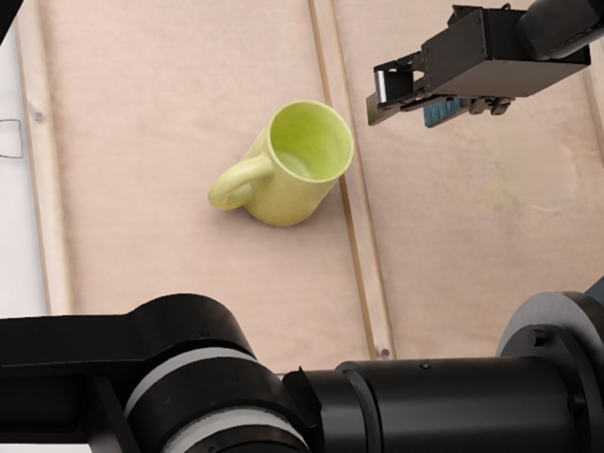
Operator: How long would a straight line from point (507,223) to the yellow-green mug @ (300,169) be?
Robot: Approx. 0.20 m
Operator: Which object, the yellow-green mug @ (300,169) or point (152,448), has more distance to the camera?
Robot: The yellow-green mug @ (300,169)
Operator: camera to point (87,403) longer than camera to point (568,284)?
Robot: No
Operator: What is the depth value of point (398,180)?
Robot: Approx. 2.12 m
